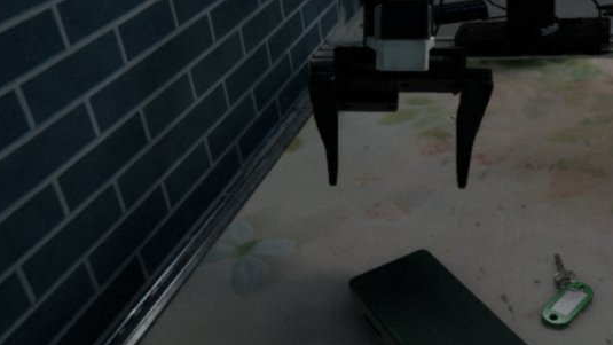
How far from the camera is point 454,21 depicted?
104.2cm

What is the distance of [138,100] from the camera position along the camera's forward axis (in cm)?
64.9

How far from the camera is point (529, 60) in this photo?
89.8cm

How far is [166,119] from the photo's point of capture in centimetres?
69.4

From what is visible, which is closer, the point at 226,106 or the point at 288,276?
the point at 288,276

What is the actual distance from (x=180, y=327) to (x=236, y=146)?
31.5 centimetres

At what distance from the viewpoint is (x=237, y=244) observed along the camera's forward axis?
64.9 cm

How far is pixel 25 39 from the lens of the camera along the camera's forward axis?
20.50 inches

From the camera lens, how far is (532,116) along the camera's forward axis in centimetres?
76.6

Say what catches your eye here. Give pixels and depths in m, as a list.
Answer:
- key (574, 296): 0.509 m

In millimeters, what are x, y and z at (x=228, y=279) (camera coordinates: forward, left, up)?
(606, 68, -93)

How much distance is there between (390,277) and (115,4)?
0.337 metres

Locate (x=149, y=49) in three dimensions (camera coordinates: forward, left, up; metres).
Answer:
(0.660, 0.150, 0.117)

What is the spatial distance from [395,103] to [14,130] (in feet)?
0.964

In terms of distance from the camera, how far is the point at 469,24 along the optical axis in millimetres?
985

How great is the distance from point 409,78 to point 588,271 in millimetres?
206

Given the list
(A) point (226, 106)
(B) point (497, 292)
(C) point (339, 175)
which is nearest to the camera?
(B) point (497, 292)
